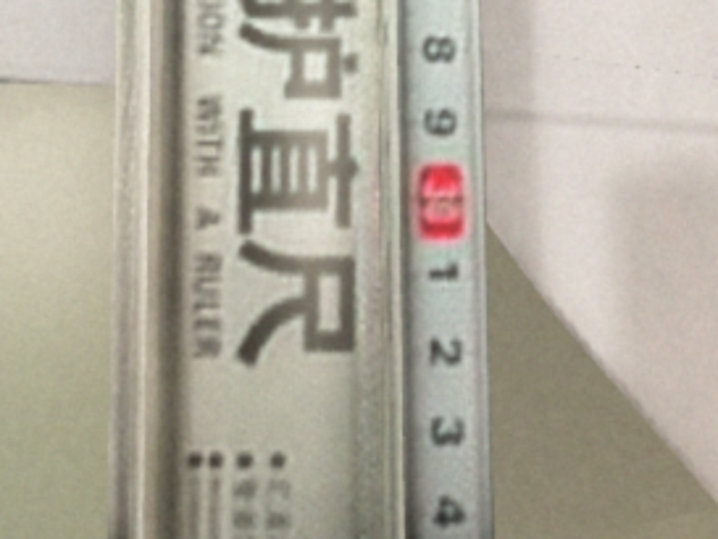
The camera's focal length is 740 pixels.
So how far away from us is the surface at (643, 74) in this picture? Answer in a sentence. It's roughly 0.152 m from the lens.
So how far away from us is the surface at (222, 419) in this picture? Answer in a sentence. It's roughly 0.101 m from the lens.
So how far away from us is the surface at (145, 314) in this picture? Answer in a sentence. It's roughly 0.091 m from the lens.
